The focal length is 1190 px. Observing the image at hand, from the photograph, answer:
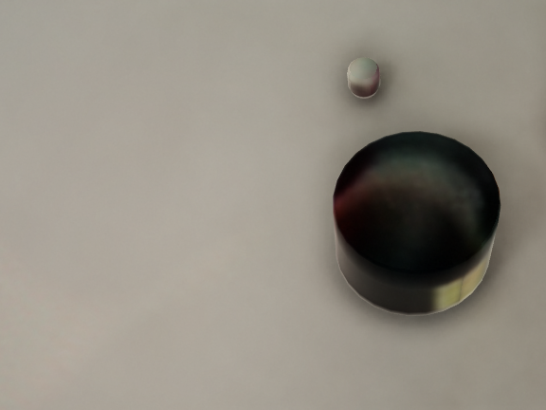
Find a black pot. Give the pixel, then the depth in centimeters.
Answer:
(431, 185), 35.7 centimeters

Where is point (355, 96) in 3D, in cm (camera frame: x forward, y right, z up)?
(42.0, 2.9, 3.8)

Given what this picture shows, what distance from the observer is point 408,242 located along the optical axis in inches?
13.75

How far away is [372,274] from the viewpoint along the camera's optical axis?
1.171 feet

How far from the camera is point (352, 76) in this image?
0.410m

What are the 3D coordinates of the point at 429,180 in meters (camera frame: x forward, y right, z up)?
(0.358, 0.047, 0.007)

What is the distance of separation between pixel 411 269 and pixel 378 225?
0.017 m

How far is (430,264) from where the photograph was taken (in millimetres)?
345

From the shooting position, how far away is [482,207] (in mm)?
352

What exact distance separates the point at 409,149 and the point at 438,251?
36 millimetres

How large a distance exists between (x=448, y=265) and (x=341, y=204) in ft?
0.123

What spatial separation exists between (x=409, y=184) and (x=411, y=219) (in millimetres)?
12

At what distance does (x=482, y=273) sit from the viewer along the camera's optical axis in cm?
37.1

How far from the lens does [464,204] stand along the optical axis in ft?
1.158

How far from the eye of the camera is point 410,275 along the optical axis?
0.348 metres
